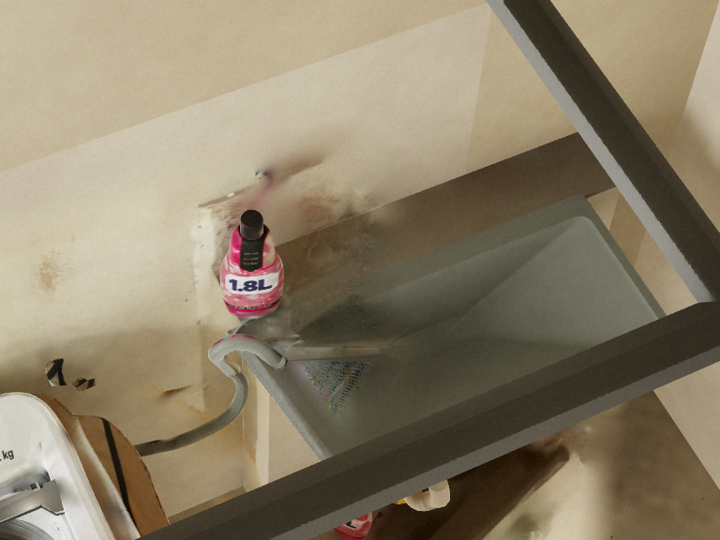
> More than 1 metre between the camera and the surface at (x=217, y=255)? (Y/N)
Y
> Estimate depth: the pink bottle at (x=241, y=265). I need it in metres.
3.25
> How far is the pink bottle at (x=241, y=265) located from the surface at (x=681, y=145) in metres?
1.16
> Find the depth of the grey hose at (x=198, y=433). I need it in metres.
3.51
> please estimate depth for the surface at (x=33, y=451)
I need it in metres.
3.25
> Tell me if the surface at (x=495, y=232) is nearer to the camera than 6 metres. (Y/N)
Y
